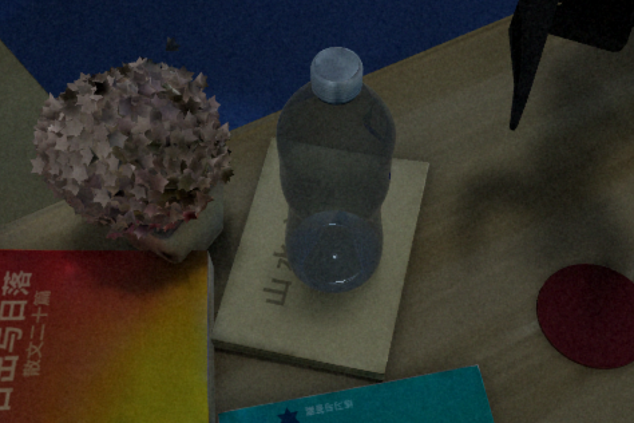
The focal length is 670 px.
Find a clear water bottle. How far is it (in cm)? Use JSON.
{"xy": [349, 193], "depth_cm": 39.3}
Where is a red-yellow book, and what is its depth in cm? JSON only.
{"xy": [42, 321], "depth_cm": 50.0}
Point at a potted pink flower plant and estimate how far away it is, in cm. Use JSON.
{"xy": [147, 162], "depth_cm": 41.2}
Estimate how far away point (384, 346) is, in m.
0.51
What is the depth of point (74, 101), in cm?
42.1
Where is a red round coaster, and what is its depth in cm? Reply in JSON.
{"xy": [598, 328], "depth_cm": 52.4}
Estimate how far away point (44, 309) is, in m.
0.50
